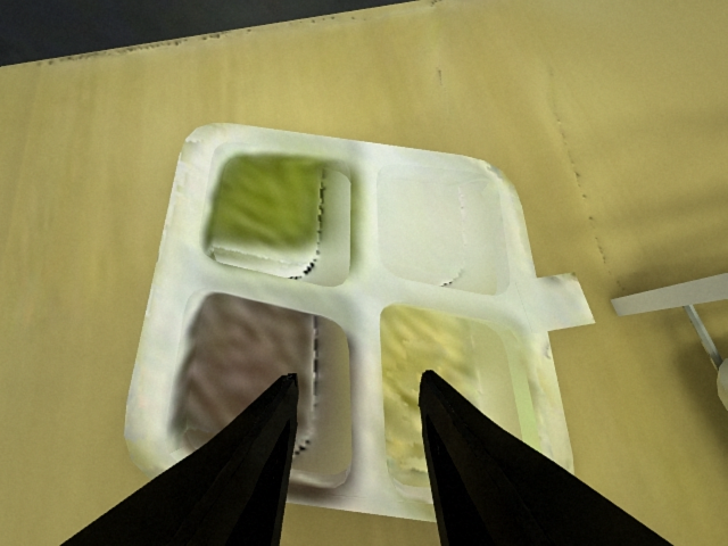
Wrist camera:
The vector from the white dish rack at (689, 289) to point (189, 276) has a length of 21 centimetres.
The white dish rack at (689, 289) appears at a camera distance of 11 centimetres.
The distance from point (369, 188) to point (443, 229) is 4 centimetres.
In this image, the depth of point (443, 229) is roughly 14 centimetres.
